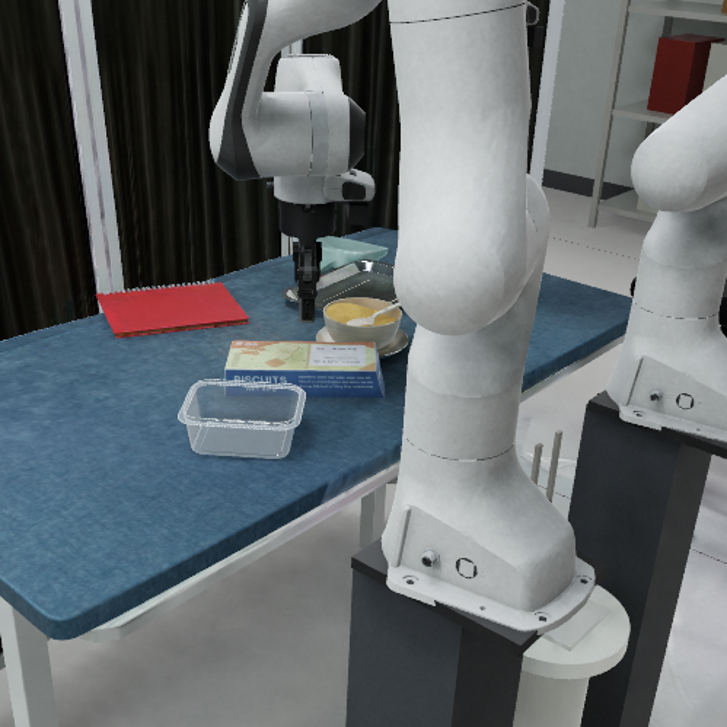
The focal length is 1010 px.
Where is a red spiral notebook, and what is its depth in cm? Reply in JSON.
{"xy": [209, 299], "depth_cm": 166.9}
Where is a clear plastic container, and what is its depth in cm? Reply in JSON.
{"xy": [206, 411], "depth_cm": 130.6}
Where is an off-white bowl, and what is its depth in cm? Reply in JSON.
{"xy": [354, 332], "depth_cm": 147.0}
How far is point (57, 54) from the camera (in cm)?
156.5
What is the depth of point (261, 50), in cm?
105.8
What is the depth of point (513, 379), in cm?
93.4
